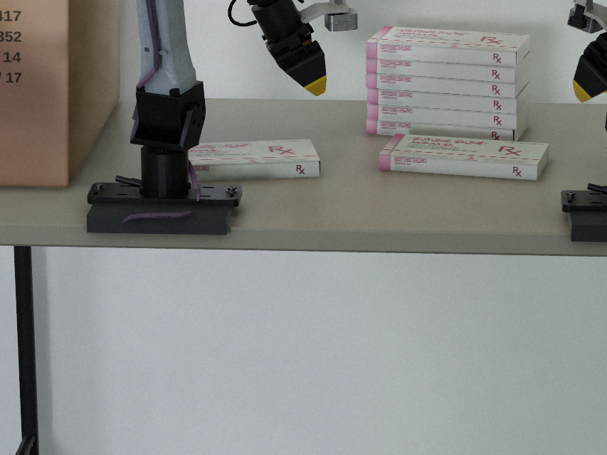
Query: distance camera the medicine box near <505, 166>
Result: ~3.11 meters.
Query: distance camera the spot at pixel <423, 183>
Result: ~3.10 meters.
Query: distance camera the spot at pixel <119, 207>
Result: ~2.93 meters.
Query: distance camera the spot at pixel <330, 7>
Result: ~3.13 meters.
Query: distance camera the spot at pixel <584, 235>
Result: ~2.86 meters.
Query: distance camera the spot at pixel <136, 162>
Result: ~3.20 meters.
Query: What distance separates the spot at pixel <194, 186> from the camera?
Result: ~2.94 meters.
